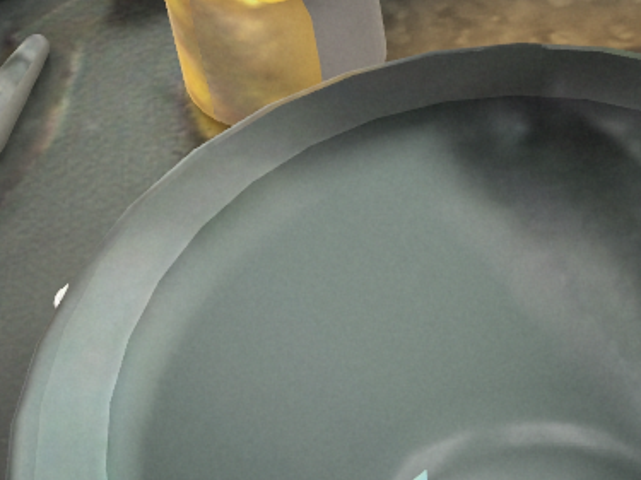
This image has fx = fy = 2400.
| camera depth of the spot at pixel 269,369 (inches) | 21.1 |
| the spot at pixel 180,262 depth estimate (inches) | 20.3 |
| the spot at pixel 364,272 observed depth (inches) | 21.5 |
